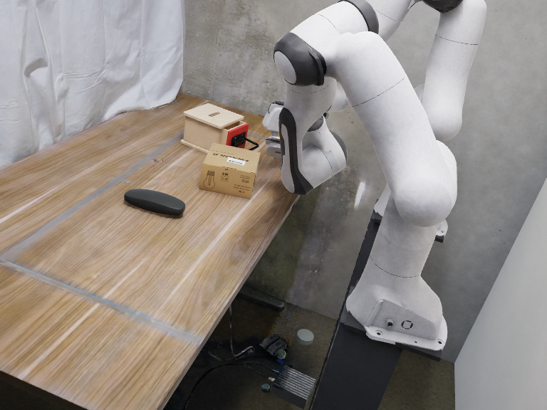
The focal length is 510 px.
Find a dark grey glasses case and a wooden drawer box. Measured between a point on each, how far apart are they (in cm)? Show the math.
Dark grey glasses case: pixel (169, 206), depth ~ 130.0 cm
Wooden drawer box: pixel (208, 122), depth ~ 164.3 cm
Offset in the image plane ~ 27.3 cm
Depth offset = 164.3 - 130.0 = 34.3 cm
Distance = sqrt(offset in the image plane**2 + depth offset**2) = sqrt(27.3**2 + 34.3**2) = 43.8 cm
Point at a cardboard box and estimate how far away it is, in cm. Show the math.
Pixel: (240, 172)
Edge pixels: (202, 165), (256, 175)
Size in the image = sqrt((256 - 202)**2 + (175 - 165)**2) = 55 px
Real size ~ 15.3 cm
Depth = focal length * real size / size in the image = 510 * 15.3 / 55 = 141.9 cm
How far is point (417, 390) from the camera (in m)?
2.132
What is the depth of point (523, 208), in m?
1.938
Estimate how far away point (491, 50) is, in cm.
175.4
